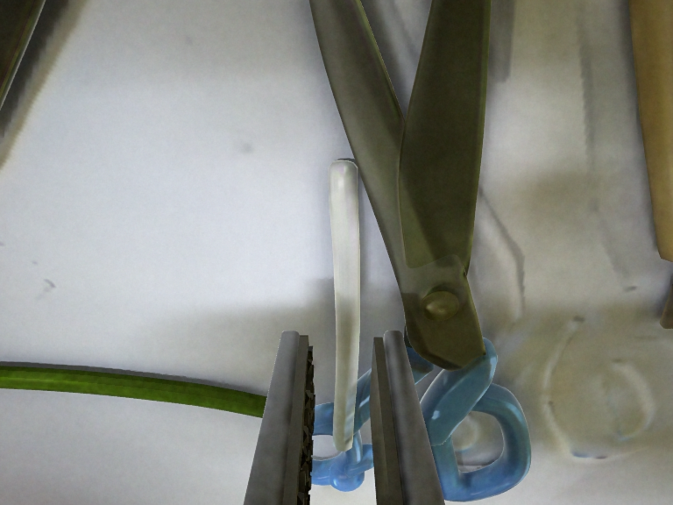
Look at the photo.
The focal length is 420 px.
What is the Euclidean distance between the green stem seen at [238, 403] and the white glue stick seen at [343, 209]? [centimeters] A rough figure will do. approx. 8 centimeters
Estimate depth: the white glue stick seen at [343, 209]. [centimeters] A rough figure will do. approx. 10 centimeters
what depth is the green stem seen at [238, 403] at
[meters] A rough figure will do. approx. 0.14 meters
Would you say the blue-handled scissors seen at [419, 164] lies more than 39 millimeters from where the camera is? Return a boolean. true
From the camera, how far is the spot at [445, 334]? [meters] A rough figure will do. approx. 0.12 meters
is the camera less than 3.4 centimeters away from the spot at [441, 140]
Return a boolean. false
